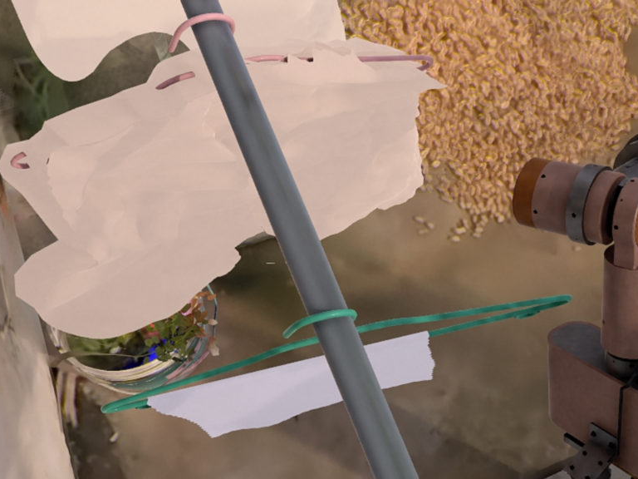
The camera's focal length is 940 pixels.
The Euclidean distance from the metal drying rail at (x=321, y=298) to the thin white cloth at (x=238, y=397) measures 11.3 in.
Of the thin white cloth at (x=238, y=397) and the metal drying rail at (x=321, y=298), the one with the larger depth is the thin white cloth.
Checking pixel (x=313, y=3) against the green plastic hanger at (x=557, y=302), the farther from the camera turns out to be pixel (x=313, y=3).
From the lens, pixel (x=230, y=244) is about 49.0 in away.
The 3D distance between the green plastic hanger at (x=557, y=302) and pixel (x=313, y=3) comes to 22.5 in.
The distance between the lens and pixel (x=310, y=167) is 45.2 in.
Along the camera's viewing axis, pixel (x=41, y=306) is 43.9 in out.
From the lens, pixel (x=380, y=105) is about 42.1 in away.
